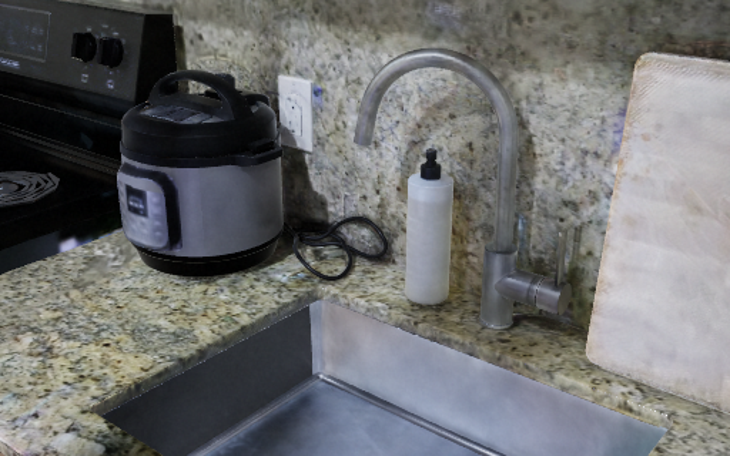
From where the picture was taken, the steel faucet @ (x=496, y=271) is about 109.4 centimeters away.
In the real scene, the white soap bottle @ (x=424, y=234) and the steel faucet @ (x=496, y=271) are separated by 11.3 centimeters, point to point.
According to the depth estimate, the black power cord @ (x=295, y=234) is 135.1 centimeters from the camera.
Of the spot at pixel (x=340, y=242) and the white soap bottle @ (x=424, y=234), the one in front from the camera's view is the white soap bottle @ (x=424, y=234).
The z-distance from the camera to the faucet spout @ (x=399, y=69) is 106.0 centimeters.
